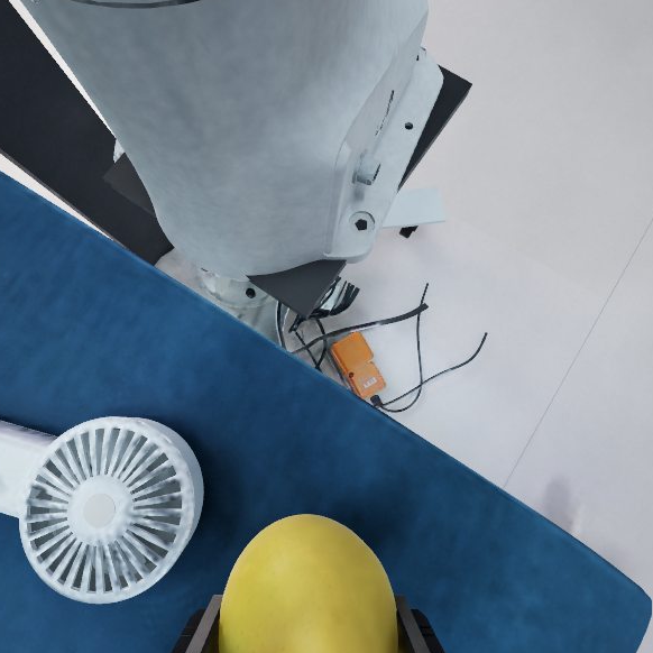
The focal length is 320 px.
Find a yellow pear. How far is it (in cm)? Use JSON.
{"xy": [285, 628], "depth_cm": 10.6}
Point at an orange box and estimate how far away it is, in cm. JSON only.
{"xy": [358, 351], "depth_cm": 86.4}
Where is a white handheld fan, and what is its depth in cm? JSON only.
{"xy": [109, 534], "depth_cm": 16.5}
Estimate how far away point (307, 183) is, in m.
0.14
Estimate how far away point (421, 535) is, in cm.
19.2
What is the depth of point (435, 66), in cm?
22.5
